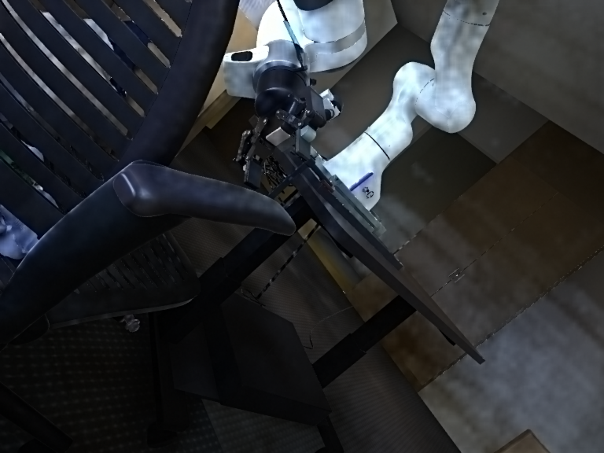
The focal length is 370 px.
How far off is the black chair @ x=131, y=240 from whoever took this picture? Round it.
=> Around 0.31 m.
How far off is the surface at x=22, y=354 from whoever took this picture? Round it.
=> Around 0.87 m.
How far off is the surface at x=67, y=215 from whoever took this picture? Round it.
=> Around 0.32 m.
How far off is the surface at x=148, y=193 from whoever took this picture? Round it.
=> Around 0.28 m.
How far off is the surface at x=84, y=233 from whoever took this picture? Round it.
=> Around 0.31 m.
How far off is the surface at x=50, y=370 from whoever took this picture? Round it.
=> Around 0.90 m.
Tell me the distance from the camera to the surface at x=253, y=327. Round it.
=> Around 1.38 m.
